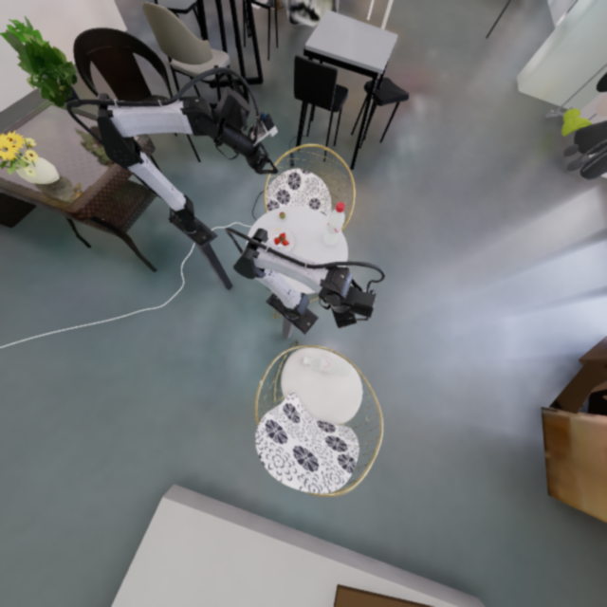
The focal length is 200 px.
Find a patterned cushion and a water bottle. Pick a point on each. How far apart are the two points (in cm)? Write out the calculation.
Patterned cushion: pixel (331, 462), depth ≈ 67.2 cm
Water bottle: pixel (316, 364), depth ≈ 94.2 cm
Offset in the image plane ≈ 25.2 cm
Depth offset = 94.2 - 67.2 = 27.0 cm
Distance = √(offset in the image plane² + depth offset²) = √(25.2² + 27.0²) = 36.9 cm
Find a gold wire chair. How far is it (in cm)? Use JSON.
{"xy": [368, 467], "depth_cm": 70.2}
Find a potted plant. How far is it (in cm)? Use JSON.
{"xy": [33, 53], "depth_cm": 86.8}
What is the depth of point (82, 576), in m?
1.007
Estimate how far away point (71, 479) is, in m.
1.119
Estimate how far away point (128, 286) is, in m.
1.503
